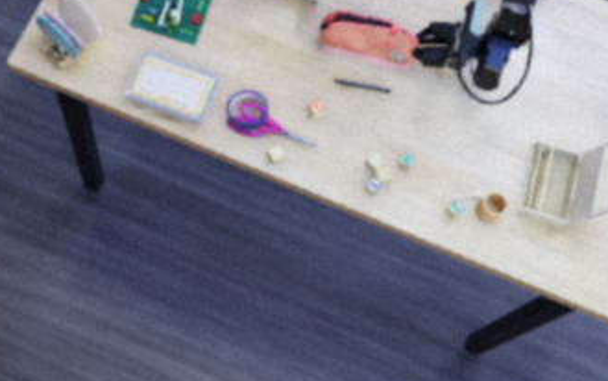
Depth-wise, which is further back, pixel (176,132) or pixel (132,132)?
pixel (132,132)
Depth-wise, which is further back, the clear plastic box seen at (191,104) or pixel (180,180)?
pixel (180,180)
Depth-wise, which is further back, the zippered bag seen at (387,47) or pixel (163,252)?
pixel (163,252)
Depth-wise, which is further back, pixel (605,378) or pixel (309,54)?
pixel (605,378)
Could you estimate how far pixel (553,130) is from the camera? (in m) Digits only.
2.1
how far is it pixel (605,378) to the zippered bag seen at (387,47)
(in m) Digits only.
1.4
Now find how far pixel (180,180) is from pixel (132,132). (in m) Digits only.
0.2
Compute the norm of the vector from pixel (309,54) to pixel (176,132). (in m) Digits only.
0.4
